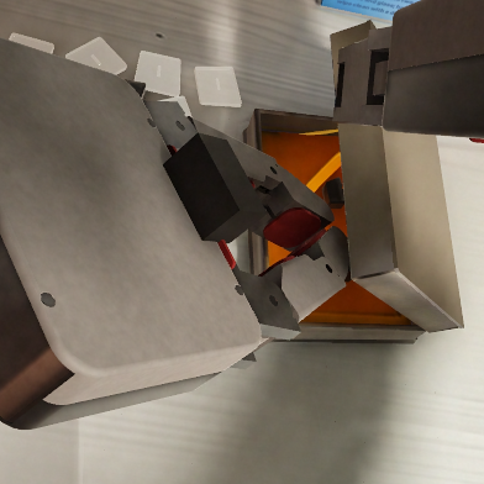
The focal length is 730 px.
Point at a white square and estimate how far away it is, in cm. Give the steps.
Position in the image: (212, 78)
Edges: (197, 87), (238, 87)
Span in the image = 238 - 197 = 41 px
Physical span: about 3.3 cm
Depth = focal length * physical span / span in the image = 730 * 3.3 / 41 = 58.8 cm
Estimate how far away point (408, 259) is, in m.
0.434
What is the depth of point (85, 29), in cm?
57.4
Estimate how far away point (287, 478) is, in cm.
49.1
